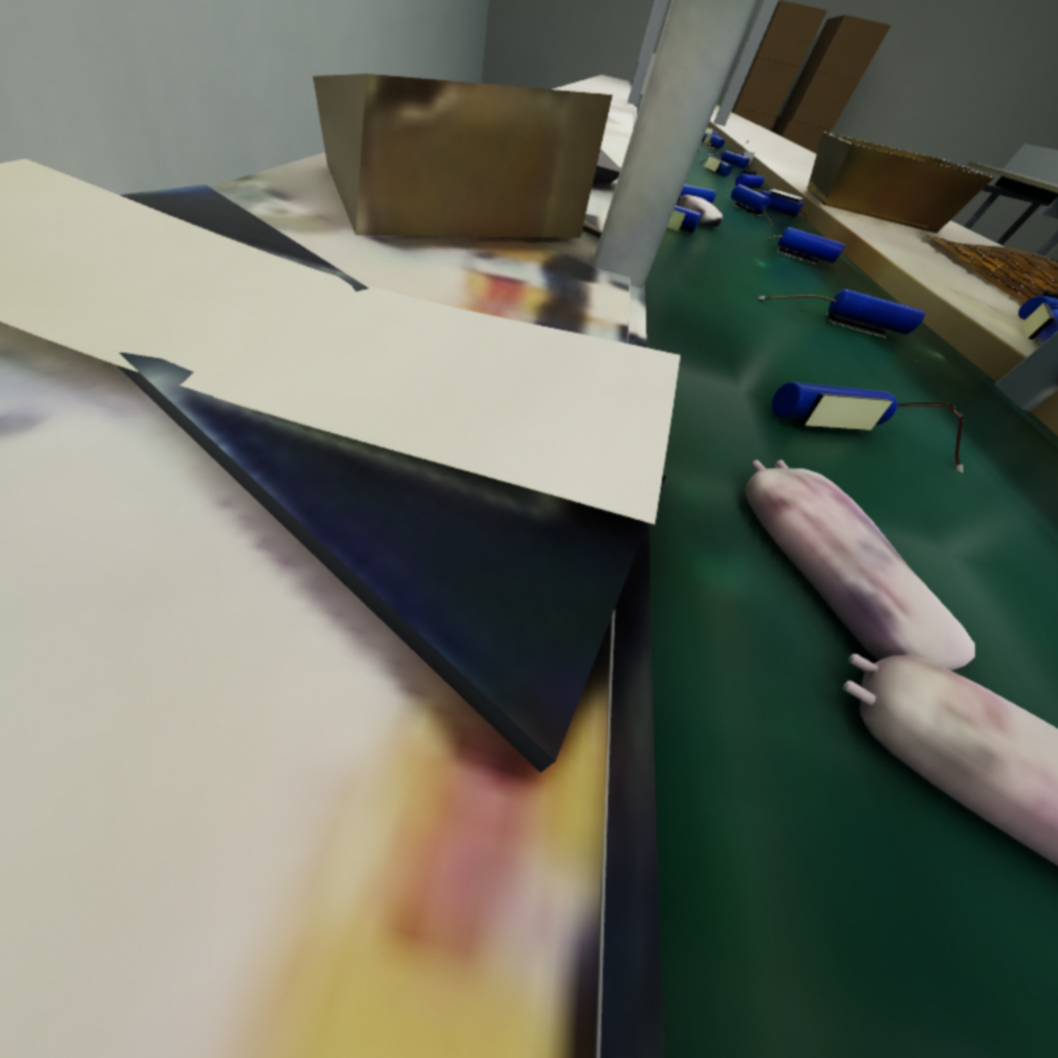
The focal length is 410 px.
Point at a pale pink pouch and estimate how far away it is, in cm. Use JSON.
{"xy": [923, 723], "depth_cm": 11.2}
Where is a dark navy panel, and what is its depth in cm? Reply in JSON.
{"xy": [509, 559], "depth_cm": 10.6}
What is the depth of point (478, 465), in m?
0.119
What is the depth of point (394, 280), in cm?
23.5
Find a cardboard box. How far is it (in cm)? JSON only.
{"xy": [421, 187], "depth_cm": 26.4}
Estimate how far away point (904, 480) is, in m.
0.221
